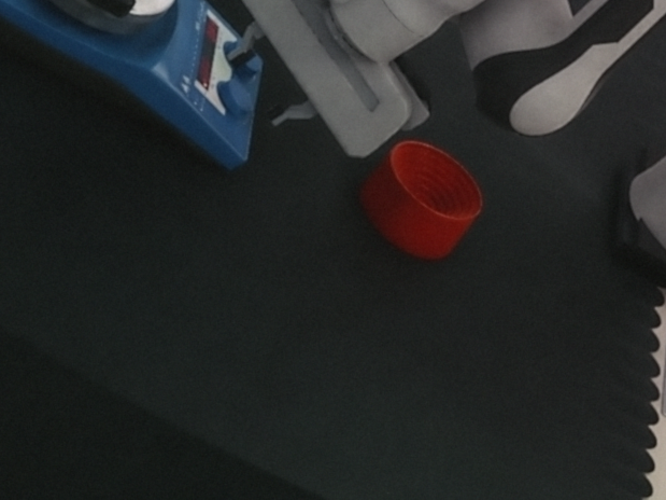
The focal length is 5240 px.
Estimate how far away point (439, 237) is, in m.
4.581
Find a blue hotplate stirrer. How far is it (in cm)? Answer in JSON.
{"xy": [176, 58], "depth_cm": 448.1}
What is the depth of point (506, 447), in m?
4.456
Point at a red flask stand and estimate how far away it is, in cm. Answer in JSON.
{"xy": [414, 172], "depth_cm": 463.0}
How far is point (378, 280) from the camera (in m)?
4.528
